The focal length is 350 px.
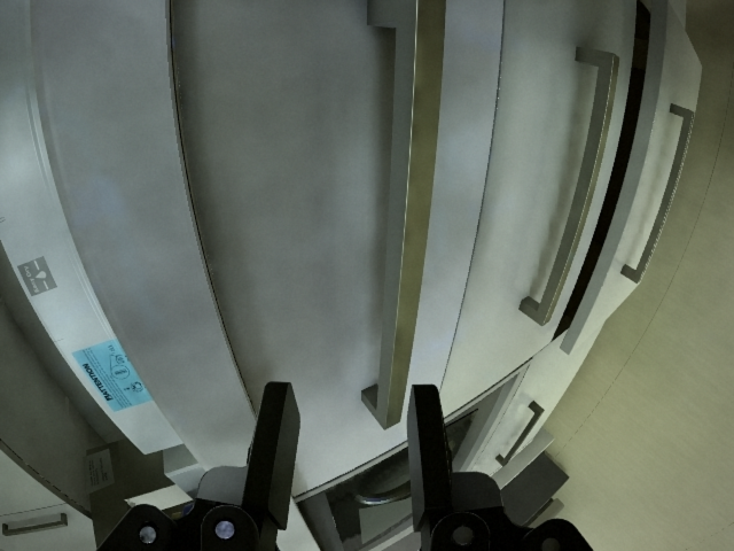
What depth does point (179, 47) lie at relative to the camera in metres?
0.082

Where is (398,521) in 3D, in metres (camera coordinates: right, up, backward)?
(0.066, -0.517, -0.598)

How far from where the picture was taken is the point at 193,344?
0.111 meters

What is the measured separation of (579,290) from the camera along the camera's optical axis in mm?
466

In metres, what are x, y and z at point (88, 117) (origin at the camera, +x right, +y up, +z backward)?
(-0.070, 0.040, -0.061)

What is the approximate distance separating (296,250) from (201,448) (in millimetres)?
106

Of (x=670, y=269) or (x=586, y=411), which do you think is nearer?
(x=670, y=269)

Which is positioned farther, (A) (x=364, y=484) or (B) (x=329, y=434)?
(A) (x=364, y=484)

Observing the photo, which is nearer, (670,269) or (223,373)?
(223,373)

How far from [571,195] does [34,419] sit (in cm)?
101.2

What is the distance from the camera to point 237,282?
139 millimetres

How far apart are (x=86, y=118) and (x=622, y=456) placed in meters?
1.197

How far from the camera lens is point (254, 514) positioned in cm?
6.1

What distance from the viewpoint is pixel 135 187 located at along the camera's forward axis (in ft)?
0.254

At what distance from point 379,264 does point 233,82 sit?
11.2 centimetres

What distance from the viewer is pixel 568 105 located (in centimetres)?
20.2

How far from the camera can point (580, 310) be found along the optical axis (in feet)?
1.263
